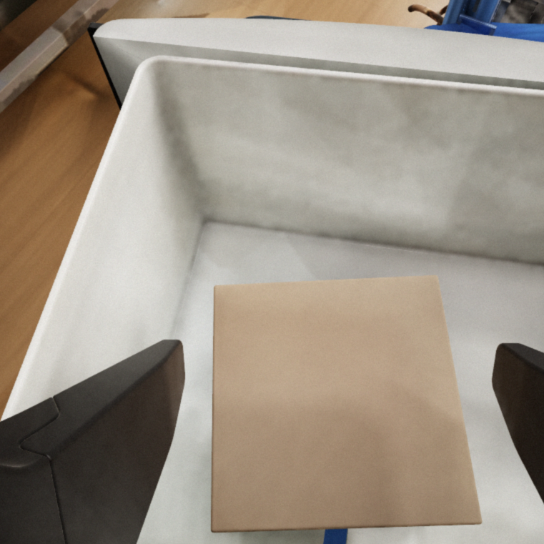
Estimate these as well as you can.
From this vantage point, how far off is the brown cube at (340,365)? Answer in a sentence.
The estimated depth of the brown cube at (340,365) from the camera is 124 mm.

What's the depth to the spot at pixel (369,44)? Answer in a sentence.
The estimated depth of the spot at pixel (369,44) from the camera is 129 mm.

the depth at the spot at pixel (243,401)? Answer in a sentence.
The estimated depth of the spot at pixel (243,401) from the camera is 122 mm.

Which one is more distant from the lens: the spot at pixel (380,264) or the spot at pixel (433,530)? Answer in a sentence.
Ranking the spot at pixel (380,264) and the spot at pixel (433,530) by depth, the farther comes out as the spot at pixel (380,264).

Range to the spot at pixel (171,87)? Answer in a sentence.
The spot at pixel (171,87) is at a depth of 142 mm.

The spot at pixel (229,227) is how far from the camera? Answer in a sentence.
The spot at pixel (229,227) sits 207 mm from the camera.

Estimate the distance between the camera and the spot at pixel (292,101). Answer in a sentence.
The range from the camera to the spot at pixel (292,101) is 139 mm.

